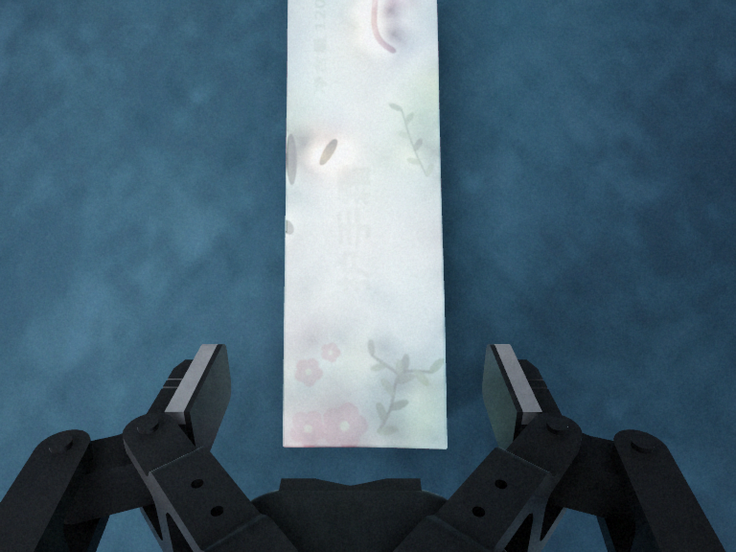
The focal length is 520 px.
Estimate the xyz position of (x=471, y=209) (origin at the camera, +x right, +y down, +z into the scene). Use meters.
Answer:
(0.047, -0.030, 0.240)

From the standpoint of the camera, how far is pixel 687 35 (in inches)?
9.79

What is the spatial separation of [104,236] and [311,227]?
108mm

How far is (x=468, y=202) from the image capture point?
0.240 meters

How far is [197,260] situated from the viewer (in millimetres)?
238

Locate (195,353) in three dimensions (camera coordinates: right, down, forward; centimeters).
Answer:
(-7.7, 3.4, 23.3)

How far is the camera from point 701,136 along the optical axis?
24.3 centimetres

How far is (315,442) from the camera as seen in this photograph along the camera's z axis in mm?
186

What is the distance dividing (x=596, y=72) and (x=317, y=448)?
8.49 inches

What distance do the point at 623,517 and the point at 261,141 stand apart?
0.202 meters

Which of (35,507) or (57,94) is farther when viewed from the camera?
(57,94)

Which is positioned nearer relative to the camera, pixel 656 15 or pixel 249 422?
pixel 249 422

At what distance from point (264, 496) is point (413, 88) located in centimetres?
15.5

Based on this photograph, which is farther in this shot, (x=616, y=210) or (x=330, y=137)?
(x=616, y=210)

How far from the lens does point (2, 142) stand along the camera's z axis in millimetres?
244

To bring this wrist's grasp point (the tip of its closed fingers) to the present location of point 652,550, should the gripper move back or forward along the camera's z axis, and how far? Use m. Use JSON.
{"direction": "back", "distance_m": 0.079}

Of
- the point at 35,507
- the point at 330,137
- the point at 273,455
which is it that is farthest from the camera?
the point at 273,455

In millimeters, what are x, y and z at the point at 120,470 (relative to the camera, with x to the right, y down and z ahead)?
(-59, 46, 125)

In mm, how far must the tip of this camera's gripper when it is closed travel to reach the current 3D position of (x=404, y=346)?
20

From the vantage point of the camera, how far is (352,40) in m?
0.204

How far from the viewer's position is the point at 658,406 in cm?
23.0

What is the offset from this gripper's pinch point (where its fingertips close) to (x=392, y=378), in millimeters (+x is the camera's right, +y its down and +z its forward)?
(13, 9, 8)

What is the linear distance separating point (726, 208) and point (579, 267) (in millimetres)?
74

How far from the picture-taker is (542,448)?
0.402 feet

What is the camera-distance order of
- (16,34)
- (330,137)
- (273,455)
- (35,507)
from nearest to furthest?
(35,507)
(330,137)
(273,455)
(16,34)

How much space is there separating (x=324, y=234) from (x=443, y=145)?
8.4cm

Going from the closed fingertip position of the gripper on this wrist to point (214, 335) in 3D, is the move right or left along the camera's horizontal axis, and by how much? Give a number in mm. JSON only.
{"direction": "left", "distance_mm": 65}
